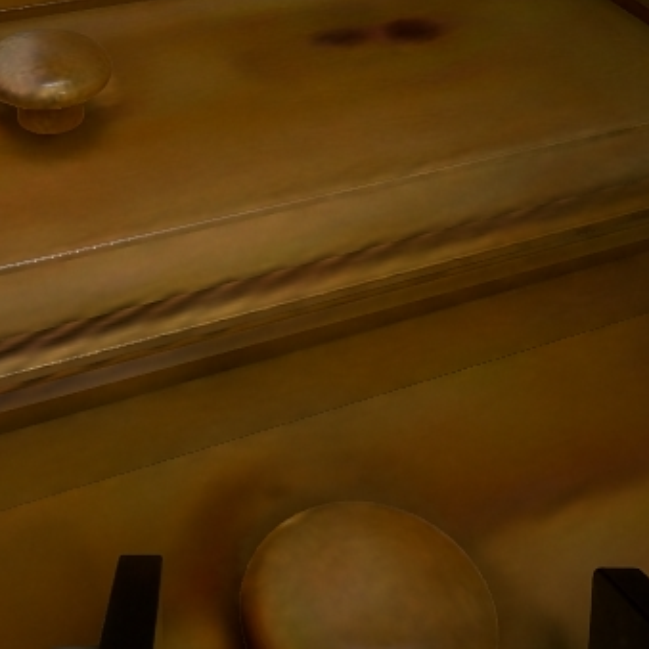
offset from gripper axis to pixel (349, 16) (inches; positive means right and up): 1.3, 5.4
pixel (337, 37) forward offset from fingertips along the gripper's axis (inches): 9.5
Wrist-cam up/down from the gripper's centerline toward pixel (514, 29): up
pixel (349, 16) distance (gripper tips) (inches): 11.5
